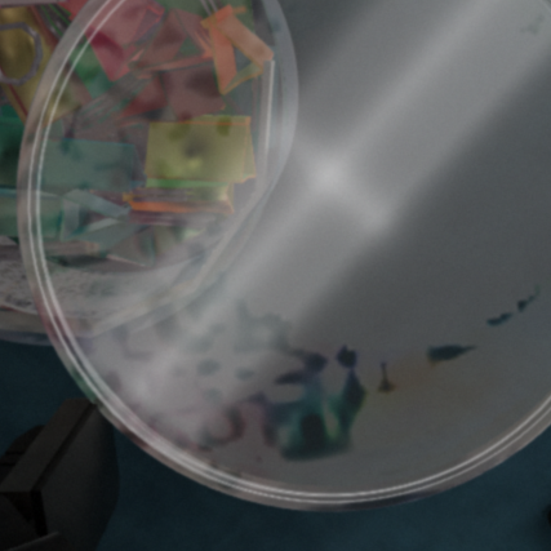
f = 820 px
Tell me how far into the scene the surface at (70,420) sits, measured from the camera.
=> 13.8 cm
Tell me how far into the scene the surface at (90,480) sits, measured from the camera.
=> 13.8 cm
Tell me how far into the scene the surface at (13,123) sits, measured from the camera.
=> 18.9 cm
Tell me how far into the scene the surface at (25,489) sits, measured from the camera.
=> 11.5 cm
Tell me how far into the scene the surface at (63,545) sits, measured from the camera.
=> 9.0 cm
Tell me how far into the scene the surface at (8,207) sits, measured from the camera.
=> 19.0 cm
